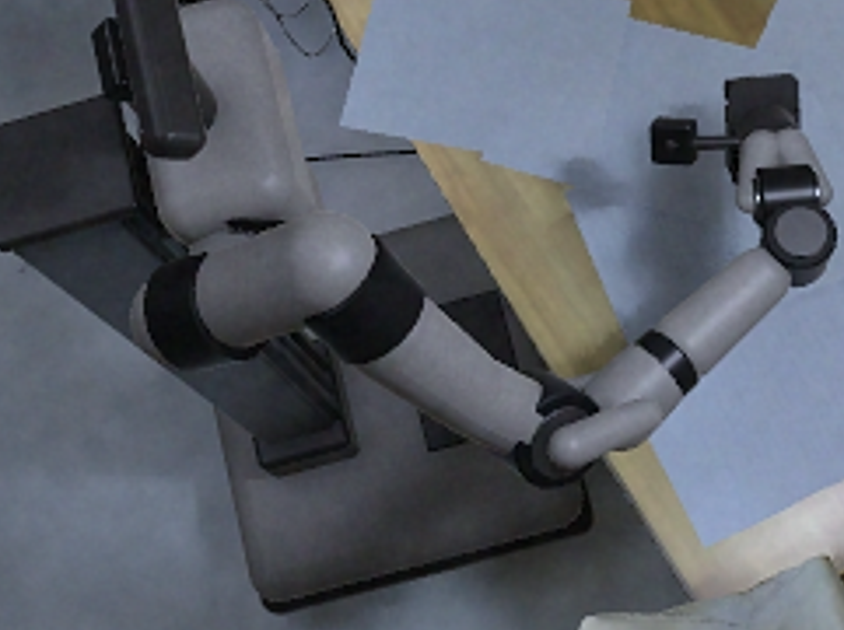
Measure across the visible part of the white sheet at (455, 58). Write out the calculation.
Real size ≈ 29.6 cm
Endpoints: (361, 42), (612, 85)
Apparent size = √((612 − 361)² + (85 − 42)²) = 255 px
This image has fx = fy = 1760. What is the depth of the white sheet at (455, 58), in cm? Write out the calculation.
Depth = focal length × real size ÷ apparent size = 1760 × 29.6 ÷ 255 = 204.3 cm
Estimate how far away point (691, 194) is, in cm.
193.1
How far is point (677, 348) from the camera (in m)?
1.501
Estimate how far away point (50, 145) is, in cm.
147.7
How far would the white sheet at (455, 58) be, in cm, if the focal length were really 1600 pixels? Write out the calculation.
Depth = focal length × real size ÷ apparent size = 1600 × 29.6 ÷ 255 = 185.7 cm
